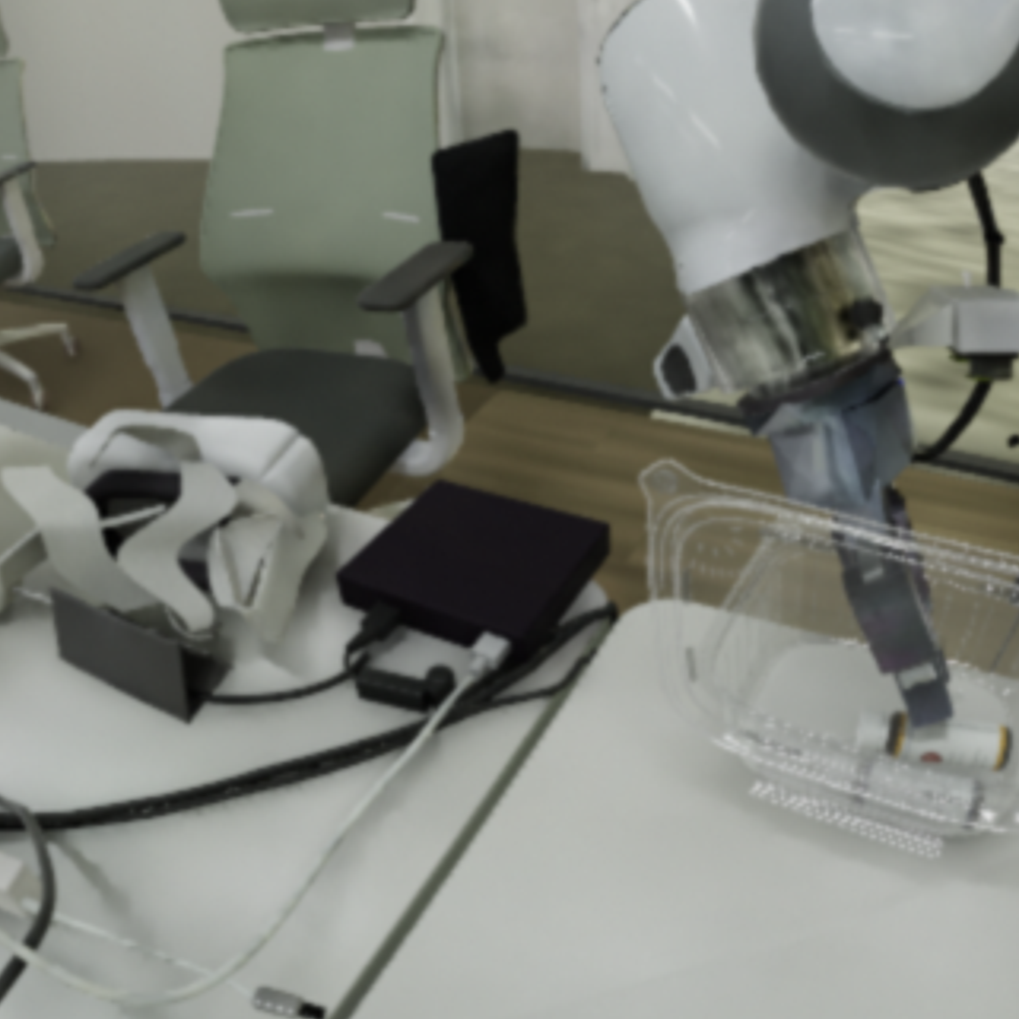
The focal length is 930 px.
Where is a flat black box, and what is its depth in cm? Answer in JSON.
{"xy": [423, 560], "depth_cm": 55.5}
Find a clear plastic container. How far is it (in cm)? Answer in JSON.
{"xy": [849, 696], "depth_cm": 32.2}
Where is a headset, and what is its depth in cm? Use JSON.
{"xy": [169, 519], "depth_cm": 49.1}
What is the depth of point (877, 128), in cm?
26.8
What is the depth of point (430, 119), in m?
1.323
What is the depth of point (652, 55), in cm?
36.2
